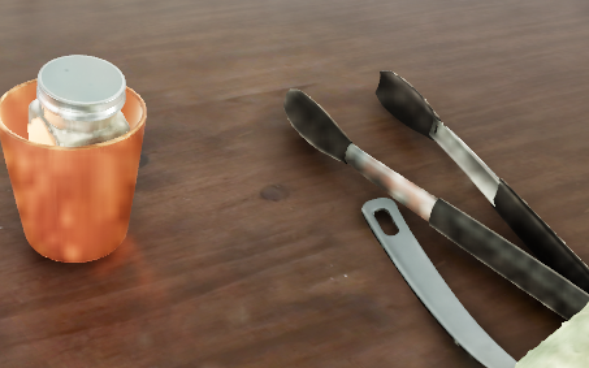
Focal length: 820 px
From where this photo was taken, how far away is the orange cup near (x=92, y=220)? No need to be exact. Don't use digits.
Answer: seventeen inches
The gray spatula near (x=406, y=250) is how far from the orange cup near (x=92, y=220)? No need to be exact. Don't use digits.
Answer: seven inches
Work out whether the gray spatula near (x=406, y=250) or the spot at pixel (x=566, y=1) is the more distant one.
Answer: the spot at pixel (x=566, y=1)
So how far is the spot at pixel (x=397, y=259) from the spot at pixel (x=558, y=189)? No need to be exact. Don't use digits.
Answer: six inches
